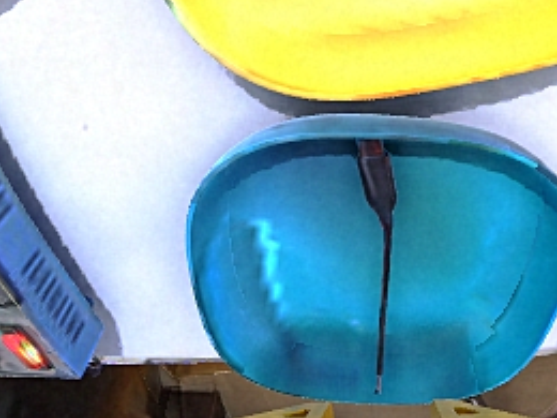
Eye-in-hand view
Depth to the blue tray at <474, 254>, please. approximately 20.1 centimetres
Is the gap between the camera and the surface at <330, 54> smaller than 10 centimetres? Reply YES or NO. NO
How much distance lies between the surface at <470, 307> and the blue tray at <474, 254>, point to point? approximately 3.5 centimetres
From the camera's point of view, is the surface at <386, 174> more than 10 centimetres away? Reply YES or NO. YES
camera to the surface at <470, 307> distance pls approximately 22.2 centimetres
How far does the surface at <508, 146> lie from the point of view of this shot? approximately 14.1 centimetres
